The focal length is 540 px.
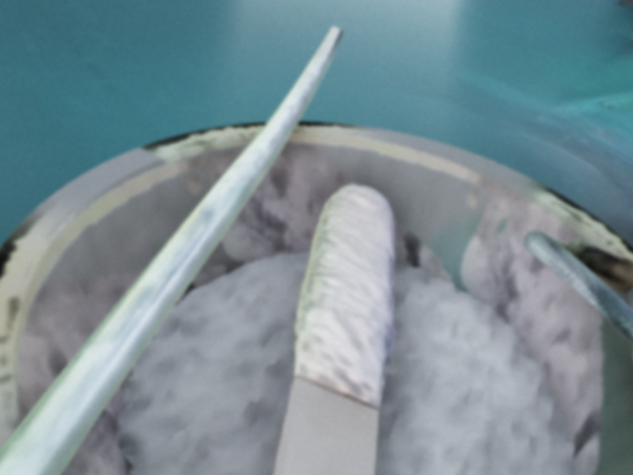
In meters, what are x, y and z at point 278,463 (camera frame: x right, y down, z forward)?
(-0.006, 0.033, 0.080)

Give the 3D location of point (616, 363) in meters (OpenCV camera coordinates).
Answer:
(0.068, 0.028, 0.117)

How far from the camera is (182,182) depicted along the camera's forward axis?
0.131m

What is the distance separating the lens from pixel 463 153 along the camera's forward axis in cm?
15.2

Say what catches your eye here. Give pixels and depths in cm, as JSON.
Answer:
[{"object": "knife", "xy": [335, 413], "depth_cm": 9.2}, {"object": "long white stick", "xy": [21, 467], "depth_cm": 6.1}]

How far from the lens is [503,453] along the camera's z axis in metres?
0.113

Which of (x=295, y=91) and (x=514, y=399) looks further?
(x=295, y=91)

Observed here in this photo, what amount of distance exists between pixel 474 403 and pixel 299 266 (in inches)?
2.31

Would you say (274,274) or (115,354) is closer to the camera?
(115,354)

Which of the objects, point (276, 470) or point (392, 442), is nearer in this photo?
point (276, 470)

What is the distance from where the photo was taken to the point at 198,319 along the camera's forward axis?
129 millimetres

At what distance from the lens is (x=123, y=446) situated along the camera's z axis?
0.343ft

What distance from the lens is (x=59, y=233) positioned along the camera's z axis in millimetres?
101

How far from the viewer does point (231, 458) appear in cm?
10.4

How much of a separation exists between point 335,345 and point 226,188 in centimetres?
3.8

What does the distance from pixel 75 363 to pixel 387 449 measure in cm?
6.3

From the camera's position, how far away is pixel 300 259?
0.154 metres

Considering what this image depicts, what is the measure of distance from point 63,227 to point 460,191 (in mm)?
100
